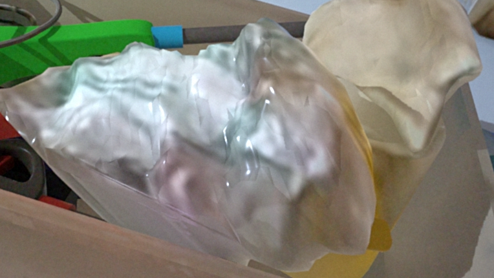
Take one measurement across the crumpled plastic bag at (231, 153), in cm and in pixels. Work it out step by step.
Real span ~ 9.8 cm
Edges: (72, 189), (361, 124)
Span in pixels = sqrt((361 - 72)**2 + (189 - 124)**2) = 296 px
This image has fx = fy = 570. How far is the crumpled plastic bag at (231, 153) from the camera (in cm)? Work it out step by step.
Distance = focal length * real span / span in pixels = 570 * 9.8 / 296 = 18.9 cm
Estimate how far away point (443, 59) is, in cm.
22.6
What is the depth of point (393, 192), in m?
0.242
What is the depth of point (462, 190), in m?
0.246
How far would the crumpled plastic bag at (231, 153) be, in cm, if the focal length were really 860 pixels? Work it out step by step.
Distance = focal length * real span / span in pixels = 860 * 9.8 / 296 = 28.5 cm
